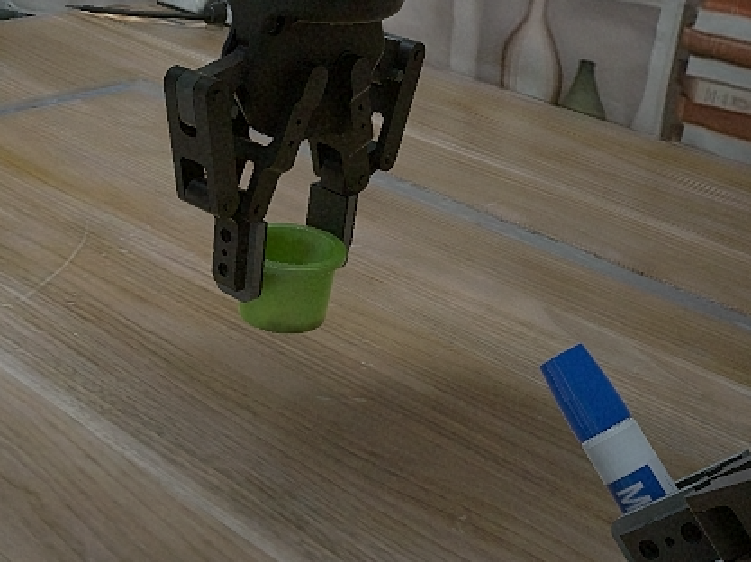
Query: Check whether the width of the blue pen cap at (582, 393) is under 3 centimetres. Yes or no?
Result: Yes
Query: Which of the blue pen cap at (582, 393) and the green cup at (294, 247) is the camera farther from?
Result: green cup
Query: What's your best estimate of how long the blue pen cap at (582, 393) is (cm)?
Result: 2.8
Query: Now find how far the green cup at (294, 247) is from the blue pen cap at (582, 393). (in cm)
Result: 20.2
